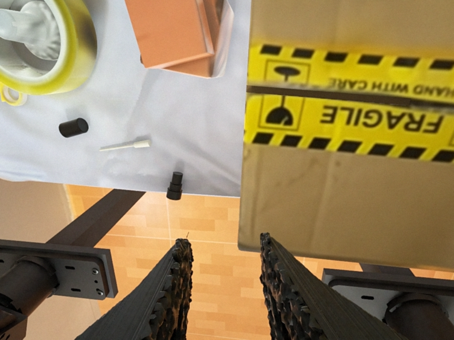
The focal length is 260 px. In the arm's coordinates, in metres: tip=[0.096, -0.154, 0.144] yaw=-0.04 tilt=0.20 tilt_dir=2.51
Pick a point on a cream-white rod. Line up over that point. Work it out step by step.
Cream-white rod: at (138, 143)
Where the gripper would land: (249, 133)
Error right in the image ~ -0.126 m
Error up in the image ~ -0.011 m
Image right, in the arm's axes = (cos(yaw), sin(yaw)) = (cos(-0.04), sin(-0.04)) = (0.999, -0.040)
Image up, in the arm's axes = (-sin(yaw), cos(yaw)) = (0.040, 0.999)
Move = error right * image right + error up * image up = -0.126 * (0.999, -0.040) + (-0.011) * (0.040, 0.999) = (-0.126, -0.006) m
Target = tip + move = (0.096, -0.154) + (-0.126, -0.006) = (-0.030, -0.160) m
Distance to move = sqrt((-0.126)**2 + (-0.006)**2) = 0.126 m
Lined up before moving (within 0.02 m)? 0.126 >= 0.02, so no
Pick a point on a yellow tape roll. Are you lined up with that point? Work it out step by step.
Yellow tape roll: at (69, 21)
Where the gripper would land: (249, 133)
Error right in the image ~ -0.163 m
Error up in the image ~ 0.111 m
Image right, in the arm's axes = (cos(yaw), sin(yaw)) = (cos(-0.04), sin(-0.04)) = (0.999, -0.040)
Image up, in the arm's axes = (-sin(yaw), cos(yaw)) = (0.040, 0.999)
Move = error right * image right + error up * image up = -0.163 * (0.999, -0.040) + 0.111 * (0.040, 0.999) = (-0.158, 0.117) m
Target = tip + move = (0.096, -0.154) + (-0.158, 0.117) = (-0.062, -0.037) m
Distance to move = sqrt((-0.158)**2 + 0.117**2) = 0.197 m
Lined up (within 0.02 m)? 0.197 >= 0.02, so no
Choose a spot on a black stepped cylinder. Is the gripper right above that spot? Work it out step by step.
Black stepped cylinder: at (176, 182)
Where the gripper would land: (249, 133)
Error right in the image ~ -0.083 m
Error up in the image ~ -0.055 m
Image right, in the arm's axes = (cos(yaw), sin(yaw)) = (cos(-0.04), sin(-0.04)) = (0.999, -0.040)
Image up, in the arm's axes = (-sin(yaw), cos(yaw)) = (0.040, 0.999)
Move = error right * image right + error up * image up = -0.083 * (0.999, -0.040) + (-0.055) * (0.040, 0.999) = (-0.085, -0.052) m
Target = tip + move = (0.096, -0.154) + (-0.085, -0.052) = (0.011, -0.206) m
Distance to move = sqrt((-0.085)**2 + (-0.052)**2) = 0.100 m
Lined up (within 0.02 m)? 0.100 >= 0.02, so no
